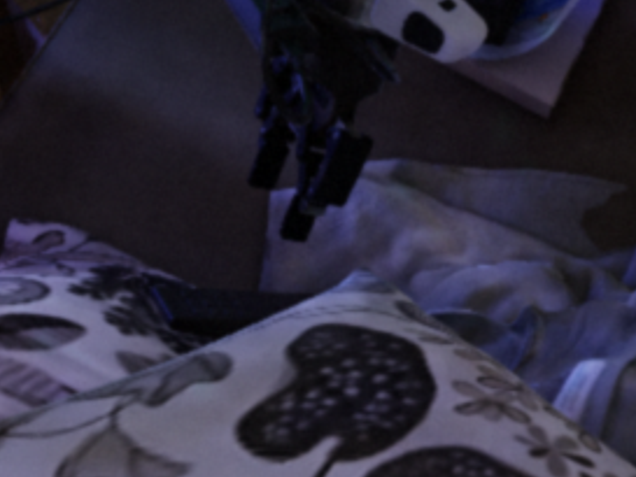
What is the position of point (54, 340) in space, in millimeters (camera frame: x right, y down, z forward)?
(-185, 72, 1660)

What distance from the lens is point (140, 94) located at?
1.967 meters

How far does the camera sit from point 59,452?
1.437 metres

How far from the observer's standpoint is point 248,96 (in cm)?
195.4

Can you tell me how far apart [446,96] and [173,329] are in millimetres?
343

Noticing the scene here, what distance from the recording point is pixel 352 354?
1484 millimetres

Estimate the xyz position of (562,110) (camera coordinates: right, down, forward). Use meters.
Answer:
(0.200, -0.105, 1.952)

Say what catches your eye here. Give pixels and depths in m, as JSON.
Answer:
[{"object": "leaf pattern pillow", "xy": [297, 475], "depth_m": 1.386}]

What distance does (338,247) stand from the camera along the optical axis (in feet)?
6.146

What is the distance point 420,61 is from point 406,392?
57.4 centimetres

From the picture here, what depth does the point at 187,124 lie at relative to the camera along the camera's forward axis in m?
1.947

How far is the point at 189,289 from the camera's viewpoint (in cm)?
179.7

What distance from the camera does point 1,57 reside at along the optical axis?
2299 millimetres
